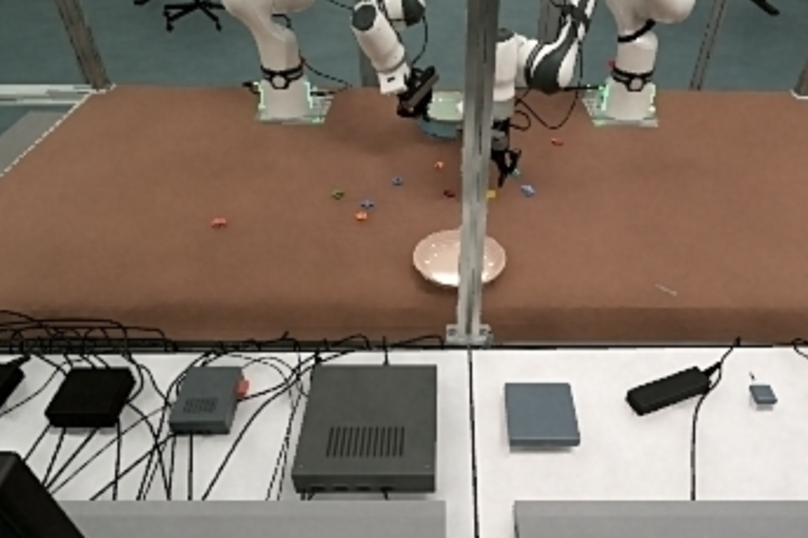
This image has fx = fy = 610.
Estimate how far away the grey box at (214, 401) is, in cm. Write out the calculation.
Real span ~ 10.1 cm
Opposite edges: (174, 401), (239, 401)
Apparent span = 239 - 174 = 65 px
Depth = focal length * real span / apparent span = 610 * 10.1 / 65 = 94.8 cm
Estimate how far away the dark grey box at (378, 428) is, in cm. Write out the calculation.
Real span ~ 21.2 cm
Opposite edges: (301, 428), (436, 428)
Apparent span = 436 - 301 = 135 px
Depth = focal length * real span / apparent span = 610 * 21.2 / 135 = 95.8 cm
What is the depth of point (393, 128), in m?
1.815
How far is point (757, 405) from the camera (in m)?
1.056
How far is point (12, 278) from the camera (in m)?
1.265
